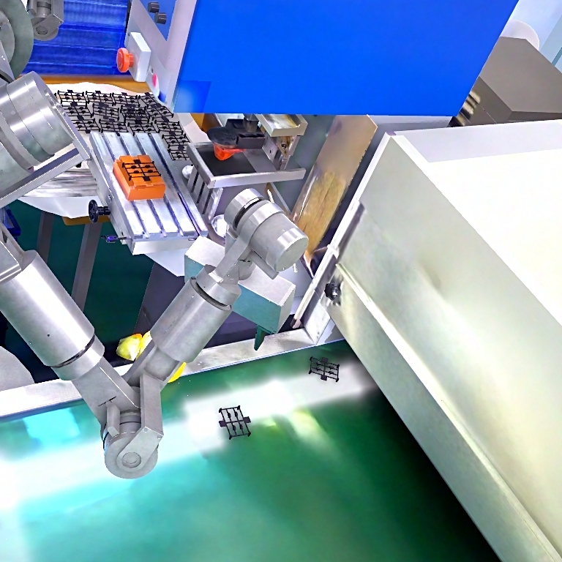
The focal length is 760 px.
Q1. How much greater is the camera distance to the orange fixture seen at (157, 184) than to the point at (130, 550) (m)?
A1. 0.24 m.

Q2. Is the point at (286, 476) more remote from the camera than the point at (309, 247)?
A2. No.

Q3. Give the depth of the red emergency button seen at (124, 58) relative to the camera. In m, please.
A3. 1.24 m.

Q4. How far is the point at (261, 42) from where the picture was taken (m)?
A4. 1.20 m.

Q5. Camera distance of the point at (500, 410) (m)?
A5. 1.24 m.

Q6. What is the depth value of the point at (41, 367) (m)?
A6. 2.26 m.

